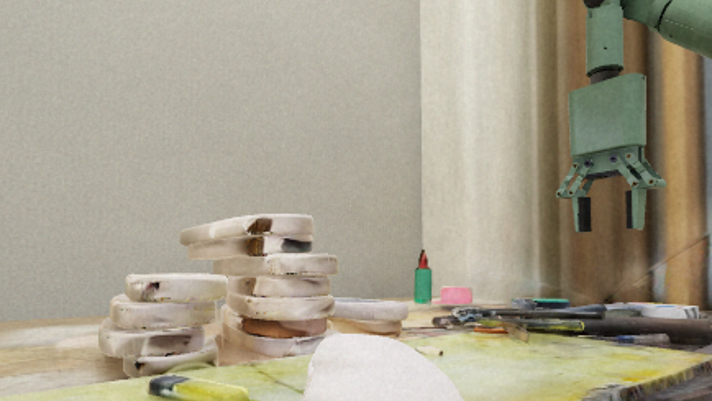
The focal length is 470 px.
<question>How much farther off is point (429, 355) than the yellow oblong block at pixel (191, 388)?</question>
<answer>153 mm.</answer>
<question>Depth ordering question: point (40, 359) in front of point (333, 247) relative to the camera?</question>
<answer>Yes.</answer>
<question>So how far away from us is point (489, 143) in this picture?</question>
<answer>1353 mm.</answer>
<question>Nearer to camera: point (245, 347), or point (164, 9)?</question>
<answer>Point (245, 347).</answer>
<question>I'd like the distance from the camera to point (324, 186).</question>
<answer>1359 mm.</answer>
